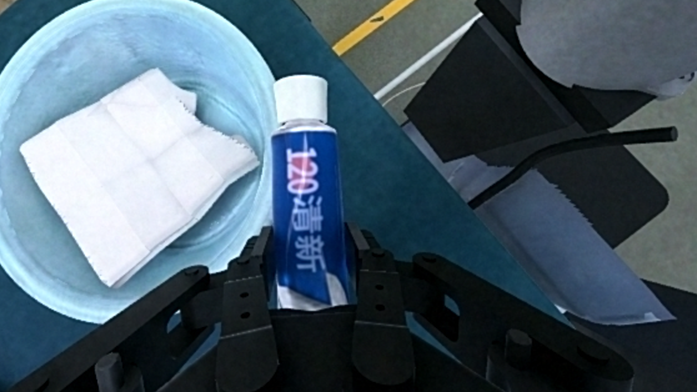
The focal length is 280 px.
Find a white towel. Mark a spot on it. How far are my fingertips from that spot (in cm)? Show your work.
Where the fingertips would meet: pixel (310, 246), depth: about 15.0 cm
White towel: pixel (148, 135), depth: about 25.9 cm
Ahead = object depth - fingertip depth = 25.9 - 15.0 = 10.9 cm
Right of the fingertips: about -15.2 cm
Down from the fingertips: about -7.3 cm
Distance = sqrt(ahead^2 + right^2 + down^2) = sqrt(10.9^2 + (-15.2)^2 + (-7.3)^2) = 20.1 cm
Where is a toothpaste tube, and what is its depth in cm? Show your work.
Position in the image: (297, 264)
Opposite edges: (272, 217), (343, 213)
Size in pixels = sqrt((343 - 272)^2 + (217 - 213)^2) = 71 px
Actual size: about 3.7 cm
Distance = focal length * actual size / size in pixels = 280 * 3.7 / 71 = 14.6 cm
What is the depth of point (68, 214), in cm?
23.0
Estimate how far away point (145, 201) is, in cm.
23.5
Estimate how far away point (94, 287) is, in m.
0.220
